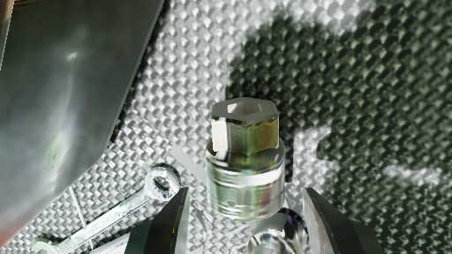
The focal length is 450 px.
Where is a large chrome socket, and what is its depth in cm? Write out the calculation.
Location: (237, 123)
Edge pixels: (244, 97), (244, 221)
Span in the image = 221 − 97 = 124 px
Actual span ≈ 4.6 cm
Distance from the camera = focal length × actual span / span in the image = 450 × 4.6 / 124 = 16.7 cm
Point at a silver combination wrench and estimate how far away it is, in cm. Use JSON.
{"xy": [78, 241], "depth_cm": 23.9}
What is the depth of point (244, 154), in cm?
15.5
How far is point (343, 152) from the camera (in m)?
0.172
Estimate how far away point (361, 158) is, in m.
0.170
